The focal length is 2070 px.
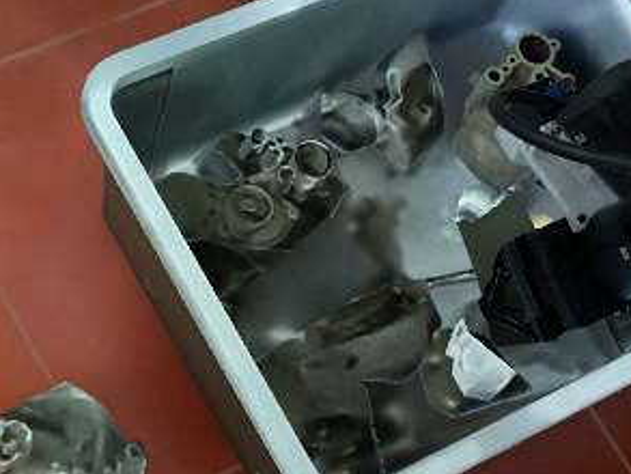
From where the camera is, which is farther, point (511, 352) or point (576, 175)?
point (511, 352)

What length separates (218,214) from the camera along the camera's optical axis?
4.182 ft

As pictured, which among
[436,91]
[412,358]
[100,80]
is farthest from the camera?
[436,91]

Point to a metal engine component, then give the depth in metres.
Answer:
(382, 100), 1.328 metres

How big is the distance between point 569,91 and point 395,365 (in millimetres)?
198

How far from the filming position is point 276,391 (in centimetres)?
124.6

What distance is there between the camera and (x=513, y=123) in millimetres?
1100

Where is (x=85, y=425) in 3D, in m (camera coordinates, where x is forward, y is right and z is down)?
(1.183, -0.131, 0.107)

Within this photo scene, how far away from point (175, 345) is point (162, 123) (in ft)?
0.451

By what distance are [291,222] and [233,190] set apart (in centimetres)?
4.6

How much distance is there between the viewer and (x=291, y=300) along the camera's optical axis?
1.315 m

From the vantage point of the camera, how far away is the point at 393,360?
1267 millimetres

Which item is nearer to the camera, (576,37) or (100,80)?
(100,80)

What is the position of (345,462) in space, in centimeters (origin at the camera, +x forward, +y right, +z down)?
(123.8, 1.8, 13.4)

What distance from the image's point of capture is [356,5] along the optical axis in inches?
50.61

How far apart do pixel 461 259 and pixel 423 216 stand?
0.038 m

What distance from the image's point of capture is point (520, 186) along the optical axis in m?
1.396

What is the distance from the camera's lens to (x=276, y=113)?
1.346 metres
